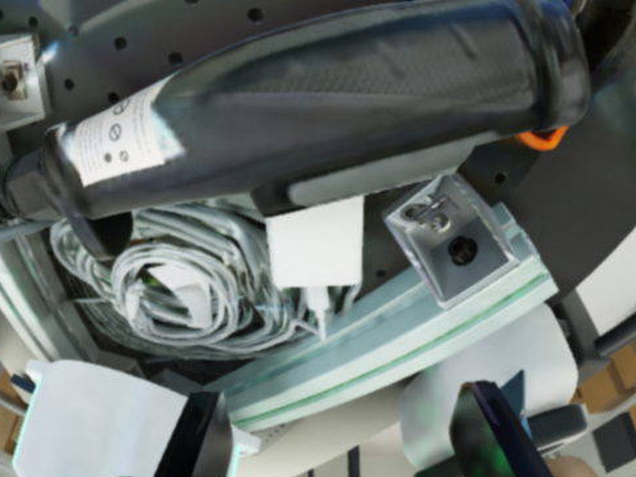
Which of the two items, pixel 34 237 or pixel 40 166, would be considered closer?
pixel 40 166

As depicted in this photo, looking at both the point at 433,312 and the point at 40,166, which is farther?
the point at 433,312

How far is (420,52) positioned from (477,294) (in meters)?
0.109

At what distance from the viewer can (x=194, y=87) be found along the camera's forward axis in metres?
0.079

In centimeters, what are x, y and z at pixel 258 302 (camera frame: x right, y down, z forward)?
(-3.1, 3.4, 18.7)

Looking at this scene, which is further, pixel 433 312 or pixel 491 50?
pixel 433 312

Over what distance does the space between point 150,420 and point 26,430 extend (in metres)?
0.097

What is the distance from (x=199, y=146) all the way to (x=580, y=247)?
245 mm

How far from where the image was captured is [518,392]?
14.1 cm

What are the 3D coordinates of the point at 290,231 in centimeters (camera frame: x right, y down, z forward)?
(-1.1, -0.3, 13.7)

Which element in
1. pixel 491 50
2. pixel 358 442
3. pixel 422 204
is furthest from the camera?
pixel 358 442

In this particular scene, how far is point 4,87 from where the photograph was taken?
0.345 ft

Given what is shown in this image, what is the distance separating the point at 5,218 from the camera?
10.1 centimetres

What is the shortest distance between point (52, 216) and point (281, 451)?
1.793ft

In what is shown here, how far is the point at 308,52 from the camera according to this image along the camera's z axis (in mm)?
77

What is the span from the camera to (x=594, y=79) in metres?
0.092

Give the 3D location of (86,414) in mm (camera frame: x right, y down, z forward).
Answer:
(-131, 106, 160)

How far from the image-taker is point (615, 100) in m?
0.131

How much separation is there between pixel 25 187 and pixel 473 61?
0.142 m

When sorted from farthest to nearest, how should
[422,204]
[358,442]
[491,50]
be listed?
[358,442] → [422,204] → [491,50]

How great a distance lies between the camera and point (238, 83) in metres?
0.078

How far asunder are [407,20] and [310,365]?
7.42 inches

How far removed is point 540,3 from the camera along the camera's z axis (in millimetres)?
67
